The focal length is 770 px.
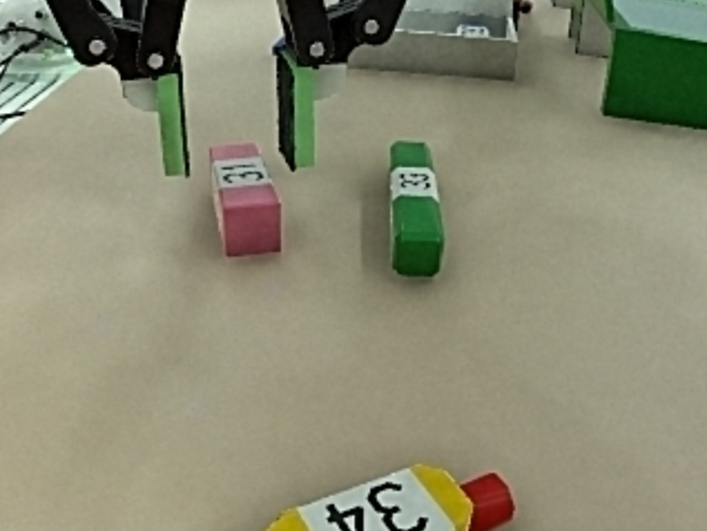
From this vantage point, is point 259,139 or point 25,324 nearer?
point 25,324

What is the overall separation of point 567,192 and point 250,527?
0.668 ft

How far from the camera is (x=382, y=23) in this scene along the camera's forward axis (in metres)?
0.239

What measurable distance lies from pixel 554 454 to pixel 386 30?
0.143 m

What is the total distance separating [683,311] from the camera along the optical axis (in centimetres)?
23.0

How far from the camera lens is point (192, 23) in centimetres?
55.4

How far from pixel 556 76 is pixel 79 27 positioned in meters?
0.319

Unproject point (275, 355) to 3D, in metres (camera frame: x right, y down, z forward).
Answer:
(-0.021, 0.025, 0.207)

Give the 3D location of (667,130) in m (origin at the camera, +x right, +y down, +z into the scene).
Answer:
(0.167, -0.072, 0.379)

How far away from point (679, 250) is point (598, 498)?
0.134m

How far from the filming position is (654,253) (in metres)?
0.263

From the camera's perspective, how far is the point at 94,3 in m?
0.233

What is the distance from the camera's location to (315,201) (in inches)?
11.41

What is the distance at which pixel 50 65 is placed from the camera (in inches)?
36.31

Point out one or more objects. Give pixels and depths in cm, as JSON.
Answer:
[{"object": "green block", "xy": [424, 226], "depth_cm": 23.9}, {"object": "green box", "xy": [659, 70], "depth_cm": 37.2}, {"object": "pink block", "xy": [241, 206], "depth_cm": 24.3}]

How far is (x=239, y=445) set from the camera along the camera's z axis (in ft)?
0.581
